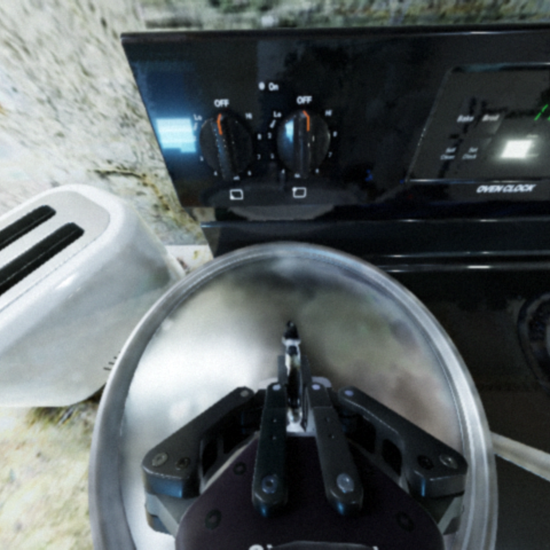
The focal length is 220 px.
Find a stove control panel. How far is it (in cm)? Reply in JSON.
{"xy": [532, 148], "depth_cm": 22.3}
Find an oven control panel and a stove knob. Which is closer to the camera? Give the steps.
Oven control panel: pixel (470, 162), depth ≈ 23.2 cm
Stove knob: pixel (313, 147), depth ≈ 20.6 cm
Compare the depths: 20.6 < 23.2
Answer: stove knob
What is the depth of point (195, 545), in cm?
6.4
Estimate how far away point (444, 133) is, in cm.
21.3
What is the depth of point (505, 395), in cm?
29.6
